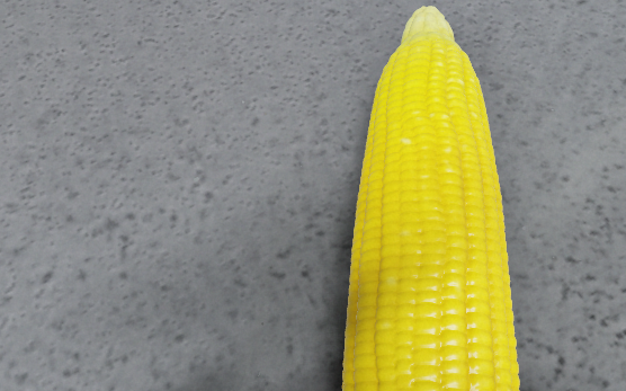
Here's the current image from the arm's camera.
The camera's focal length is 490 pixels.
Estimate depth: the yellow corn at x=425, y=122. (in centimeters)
Approximately 14.1 centimeters

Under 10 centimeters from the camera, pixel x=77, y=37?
No

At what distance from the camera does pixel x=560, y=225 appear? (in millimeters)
Approximately 164 millimeters

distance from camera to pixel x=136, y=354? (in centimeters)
Approximately 15.9 centimeters

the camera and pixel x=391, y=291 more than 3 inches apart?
Yes

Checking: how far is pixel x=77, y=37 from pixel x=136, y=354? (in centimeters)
Approximately 14.3 centimeters

